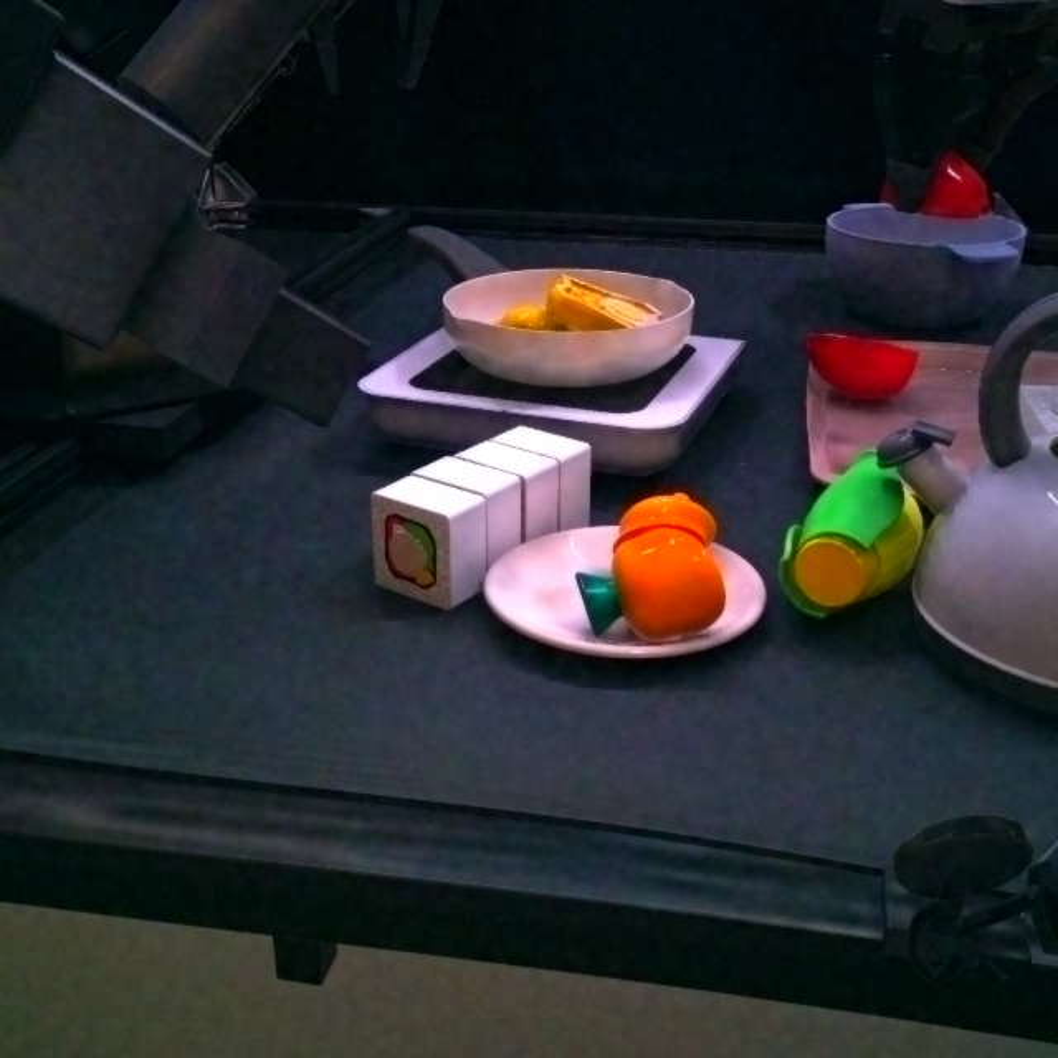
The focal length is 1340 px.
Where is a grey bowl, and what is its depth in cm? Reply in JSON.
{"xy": [971, 276], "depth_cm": 78.0}
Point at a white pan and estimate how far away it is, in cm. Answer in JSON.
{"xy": [615, 352], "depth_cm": 57.8}
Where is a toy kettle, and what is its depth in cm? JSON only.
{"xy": [1009, 579], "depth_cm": 41.4}
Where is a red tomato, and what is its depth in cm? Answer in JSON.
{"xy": [956, 179], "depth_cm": 68.7}
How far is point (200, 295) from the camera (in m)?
0.270
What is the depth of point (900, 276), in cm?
78.5
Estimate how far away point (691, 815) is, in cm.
37.3
